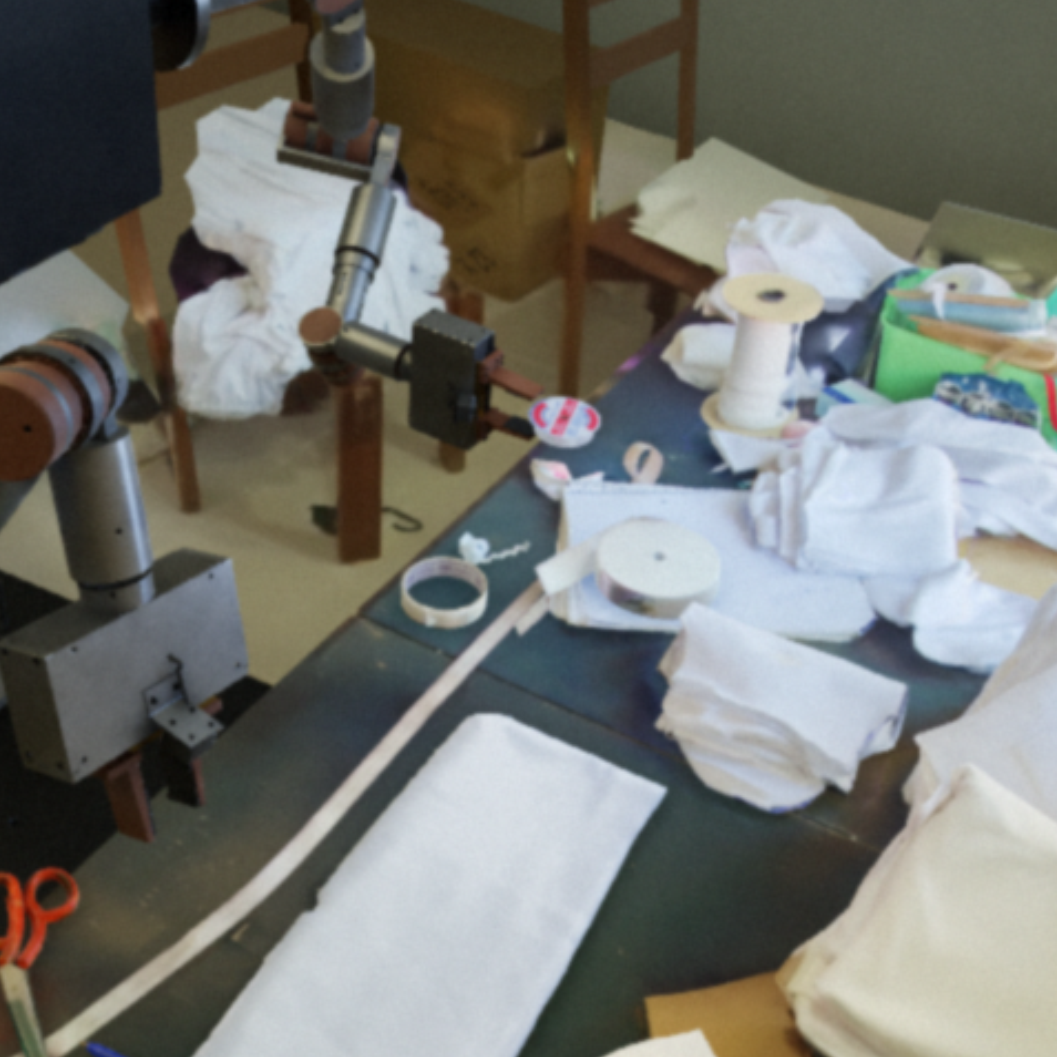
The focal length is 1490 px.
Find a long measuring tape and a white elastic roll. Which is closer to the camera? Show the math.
Long measuring tape: pixel (322, 823), depth ≈ 119.1 cm
White elastic roll: pixel (683, 570), depth ≈ 144.8 cm
Comparison: 119.1 < 144.8
Closer: long measuring tape
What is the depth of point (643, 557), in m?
1.457
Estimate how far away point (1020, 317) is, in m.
1.672
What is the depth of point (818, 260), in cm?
182.4
